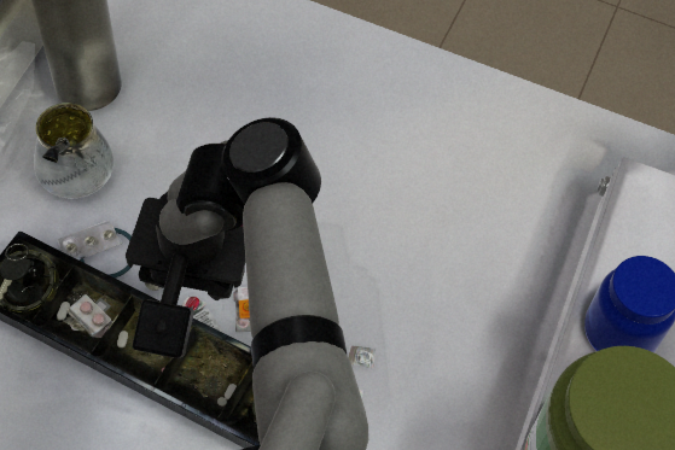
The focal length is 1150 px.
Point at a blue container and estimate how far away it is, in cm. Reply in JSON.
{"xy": [644, 304], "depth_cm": 99.0}
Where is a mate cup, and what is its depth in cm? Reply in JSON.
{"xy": [73, 171], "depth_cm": 117.4}
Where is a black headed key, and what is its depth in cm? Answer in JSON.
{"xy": [13, 263], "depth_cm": 111.7}
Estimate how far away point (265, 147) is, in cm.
85.8
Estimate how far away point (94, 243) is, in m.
1.184
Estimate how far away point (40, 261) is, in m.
1.150
